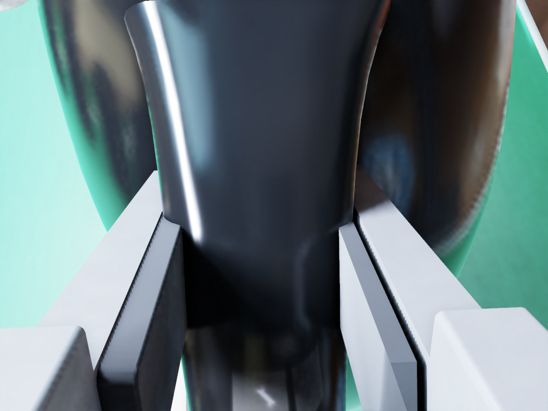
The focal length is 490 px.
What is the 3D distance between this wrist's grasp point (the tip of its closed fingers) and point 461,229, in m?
0.05

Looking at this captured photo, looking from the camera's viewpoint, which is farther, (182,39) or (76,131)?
(76,131)

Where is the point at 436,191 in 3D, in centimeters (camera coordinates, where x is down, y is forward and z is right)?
(-0.3, 9.2, 3.0)

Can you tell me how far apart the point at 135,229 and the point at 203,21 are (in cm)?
2.7

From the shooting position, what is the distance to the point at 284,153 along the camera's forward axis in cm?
5.8

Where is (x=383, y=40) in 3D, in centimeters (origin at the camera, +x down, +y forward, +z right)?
(-2.3, 6.8, 1.5)

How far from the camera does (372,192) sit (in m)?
0.07

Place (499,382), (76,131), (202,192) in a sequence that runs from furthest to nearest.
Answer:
(76,131)
(202,192)
(499,382)

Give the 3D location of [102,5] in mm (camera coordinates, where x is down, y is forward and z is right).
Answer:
(-28, 69, -24)

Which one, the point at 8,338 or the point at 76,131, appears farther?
the point at 76,131

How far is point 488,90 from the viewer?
3.45 inches

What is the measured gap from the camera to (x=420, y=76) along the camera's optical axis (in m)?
0.07

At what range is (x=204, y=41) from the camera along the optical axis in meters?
0.06

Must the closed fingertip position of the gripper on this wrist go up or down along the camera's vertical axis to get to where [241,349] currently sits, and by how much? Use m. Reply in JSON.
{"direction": "down", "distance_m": 0.017}

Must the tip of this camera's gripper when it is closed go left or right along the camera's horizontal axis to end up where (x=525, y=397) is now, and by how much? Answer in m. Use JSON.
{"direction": "right", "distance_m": 0.016}

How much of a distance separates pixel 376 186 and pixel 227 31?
0.03 metres

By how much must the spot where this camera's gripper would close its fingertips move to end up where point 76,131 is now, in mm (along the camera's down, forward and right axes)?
(-15, 17, -36)

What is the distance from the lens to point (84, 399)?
0.03 metres

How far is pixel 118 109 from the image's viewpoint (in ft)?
0.26

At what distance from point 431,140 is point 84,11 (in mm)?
58

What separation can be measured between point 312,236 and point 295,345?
0.044 feet

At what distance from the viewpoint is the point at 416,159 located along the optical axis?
0.08 metres

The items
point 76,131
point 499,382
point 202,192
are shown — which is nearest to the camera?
point 499,382

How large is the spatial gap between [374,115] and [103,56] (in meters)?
0.04

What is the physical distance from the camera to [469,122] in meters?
0.09

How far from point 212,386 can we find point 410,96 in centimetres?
5.0
